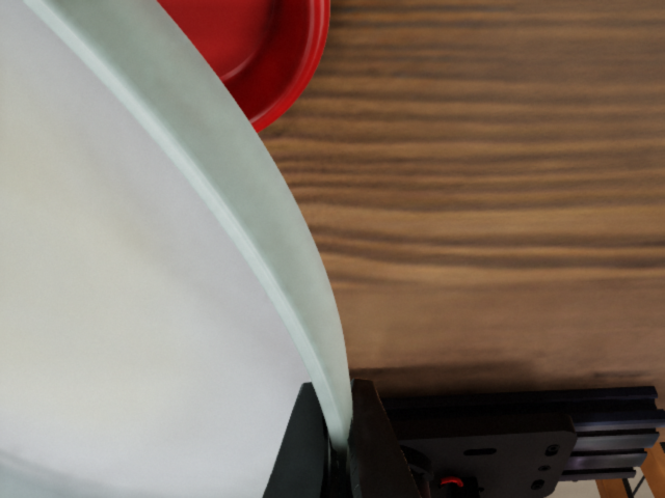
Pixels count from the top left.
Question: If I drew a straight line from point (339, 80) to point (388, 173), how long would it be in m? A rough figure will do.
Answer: Roughly 0.04 meters in a straight line.

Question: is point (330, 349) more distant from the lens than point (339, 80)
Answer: no

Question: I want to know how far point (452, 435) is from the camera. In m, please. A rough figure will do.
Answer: Its depth is about 0.35 meters.

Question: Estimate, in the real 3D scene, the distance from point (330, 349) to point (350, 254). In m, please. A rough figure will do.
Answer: 0.21 meters

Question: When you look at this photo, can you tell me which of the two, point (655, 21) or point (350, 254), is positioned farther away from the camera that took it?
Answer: The more distant is point (350, 254).

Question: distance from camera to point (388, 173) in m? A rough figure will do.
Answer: Roughly 0.27 meters.

